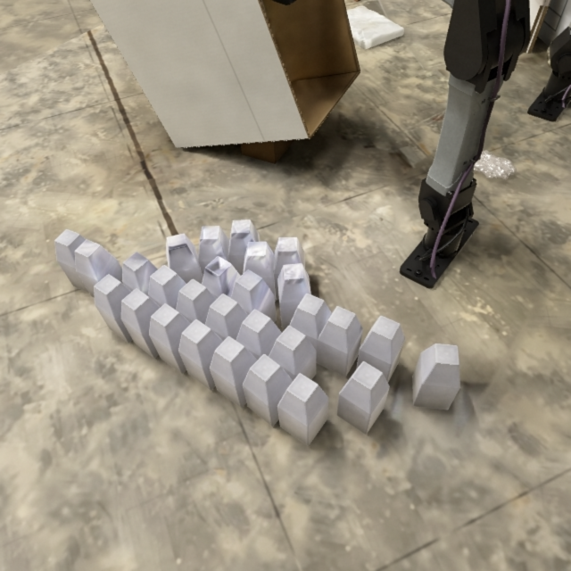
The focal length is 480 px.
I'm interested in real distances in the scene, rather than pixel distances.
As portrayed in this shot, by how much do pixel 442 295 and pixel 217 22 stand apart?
2.042 ft

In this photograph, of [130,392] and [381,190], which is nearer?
[130,392]

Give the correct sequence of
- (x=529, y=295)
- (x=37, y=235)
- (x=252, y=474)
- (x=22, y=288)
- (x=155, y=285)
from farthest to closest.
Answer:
(x=37, y=235), (x=22, y=288), (x=529, y=295), (x=155, y=285), (x=252, y=474)

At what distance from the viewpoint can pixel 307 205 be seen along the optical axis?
1010 mm

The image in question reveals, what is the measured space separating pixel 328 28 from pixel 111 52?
0.77 metres

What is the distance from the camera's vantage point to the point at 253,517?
2.111 ft

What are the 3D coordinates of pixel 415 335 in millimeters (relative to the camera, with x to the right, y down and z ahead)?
(217, 84, 805)

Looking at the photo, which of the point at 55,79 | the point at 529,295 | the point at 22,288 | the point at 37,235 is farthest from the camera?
the point at 55,79

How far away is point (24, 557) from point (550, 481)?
0.71 meters

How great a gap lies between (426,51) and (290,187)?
0.69 meters

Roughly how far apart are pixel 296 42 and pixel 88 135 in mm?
557

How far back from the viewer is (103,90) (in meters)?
1.33

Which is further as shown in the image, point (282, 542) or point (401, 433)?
point (401, 433)

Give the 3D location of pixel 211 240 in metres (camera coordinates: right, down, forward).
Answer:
(-0.123, -0.075, 0.800)

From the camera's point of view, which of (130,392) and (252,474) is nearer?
(252,474)

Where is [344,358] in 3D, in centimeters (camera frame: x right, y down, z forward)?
(8.9, 10.9, 71.8)

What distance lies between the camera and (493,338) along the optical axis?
2.608ft

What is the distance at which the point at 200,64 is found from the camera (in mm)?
926

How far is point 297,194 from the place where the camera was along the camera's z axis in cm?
103.3

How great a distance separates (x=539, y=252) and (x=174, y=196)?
29.32 inches

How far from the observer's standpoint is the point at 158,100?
105.3 centimetres

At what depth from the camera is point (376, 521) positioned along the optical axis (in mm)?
634

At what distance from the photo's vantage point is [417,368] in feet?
2.37
